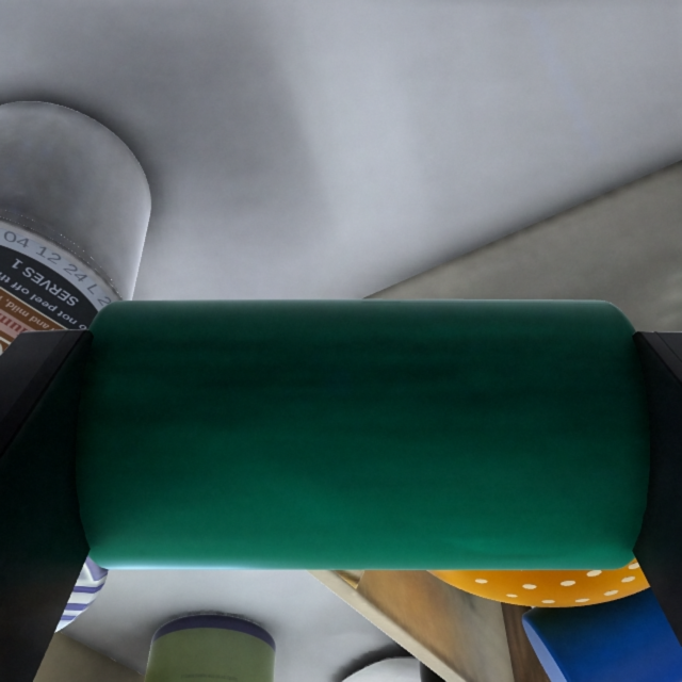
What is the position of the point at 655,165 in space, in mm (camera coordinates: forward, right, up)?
(150, 64, 36)

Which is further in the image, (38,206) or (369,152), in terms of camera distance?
(369,152)

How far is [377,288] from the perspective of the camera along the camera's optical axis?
172mm

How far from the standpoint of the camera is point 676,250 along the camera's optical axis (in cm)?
13.4

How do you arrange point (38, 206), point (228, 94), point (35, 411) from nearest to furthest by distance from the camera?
1. point (35, 411)
2. point (38, 206)
3. point (228, 94)

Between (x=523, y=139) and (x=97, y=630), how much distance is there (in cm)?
26.0

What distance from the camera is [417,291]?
165 mm

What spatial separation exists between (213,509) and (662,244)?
0.102 m

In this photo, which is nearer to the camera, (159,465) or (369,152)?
(159,465)

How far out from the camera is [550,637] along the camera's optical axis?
169 mm

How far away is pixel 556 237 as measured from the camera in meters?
0.153

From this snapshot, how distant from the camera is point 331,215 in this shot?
0.518 ft

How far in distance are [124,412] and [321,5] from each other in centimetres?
8.6

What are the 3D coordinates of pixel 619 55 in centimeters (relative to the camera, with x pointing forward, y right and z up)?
(13.4, 5.0, 5.2)

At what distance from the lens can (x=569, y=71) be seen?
0.445ft

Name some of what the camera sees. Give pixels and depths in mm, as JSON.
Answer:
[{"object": "green block", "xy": [429, 386], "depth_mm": 75}]

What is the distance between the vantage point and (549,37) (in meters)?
0.131
